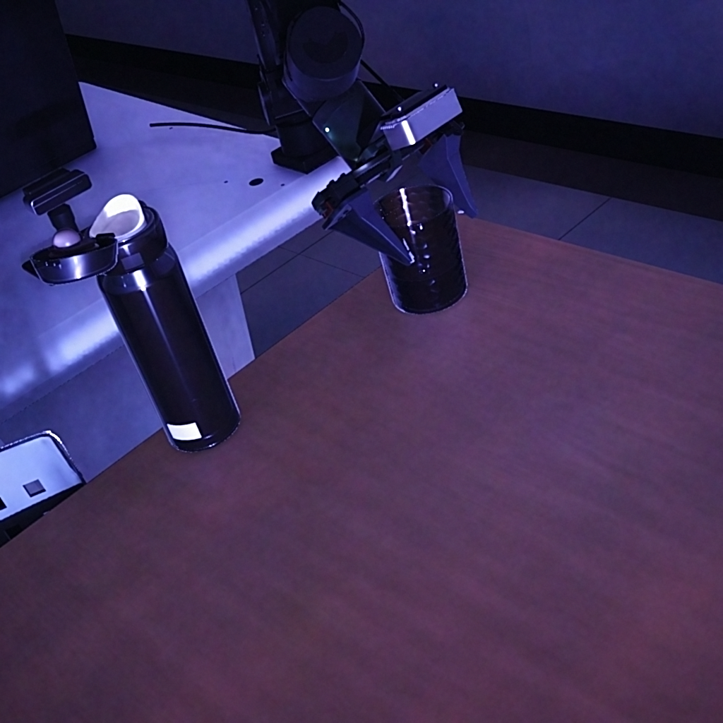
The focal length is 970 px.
1. What's the range from the camera to the black bottle lid at [109, 239]?
0.700 m
2. What's the range from the camera to the dark insulated bottle at [176, 374]?
0.778 m
3. What's the range from the camera to the spot at pixel [515, 176]?
2.674 m
4. What's the range from the camera to the spot at pixel [467, 276]?
0.949 m
5. What's the range from the camera to the spot at pixel [412, 641]?
0.624 m
6. What's the range from the camera to the spot at pixel [211, 522]?
0.756 m
